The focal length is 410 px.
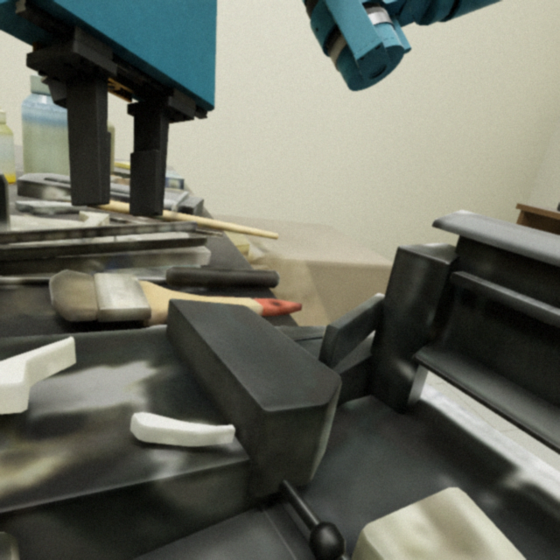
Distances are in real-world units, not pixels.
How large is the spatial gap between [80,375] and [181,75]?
207mm

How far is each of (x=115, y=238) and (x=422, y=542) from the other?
0.38 m

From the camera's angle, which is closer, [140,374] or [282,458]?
[282,458]

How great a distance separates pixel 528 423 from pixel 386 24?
467mm

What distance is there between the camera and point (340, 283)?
1239mm

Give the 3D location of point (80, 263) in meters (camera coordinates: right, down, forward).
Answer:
(-0.164, -0.013, 0.338)

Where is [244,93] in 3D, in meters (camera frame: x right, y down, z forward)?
(-0.173, -0.912, 2.003)

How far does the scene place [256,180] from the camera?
217.9cm

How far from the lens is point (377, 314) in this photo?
0.643 ft

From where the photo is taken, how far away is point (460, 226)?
168mm

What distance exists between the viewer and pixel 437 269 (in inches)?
6.85

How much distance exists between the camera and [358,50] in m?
0.44

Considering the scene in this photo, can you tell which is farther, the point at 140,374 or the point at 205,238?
the point at 205,238

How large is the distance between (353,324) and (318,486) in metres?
0.06

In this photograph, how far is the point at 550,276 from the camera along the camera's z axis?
0.15 m

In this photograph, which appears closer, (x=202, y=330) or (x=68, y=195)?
(x=202, y=330)

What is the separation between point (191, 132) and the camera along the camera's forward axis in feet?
6.54
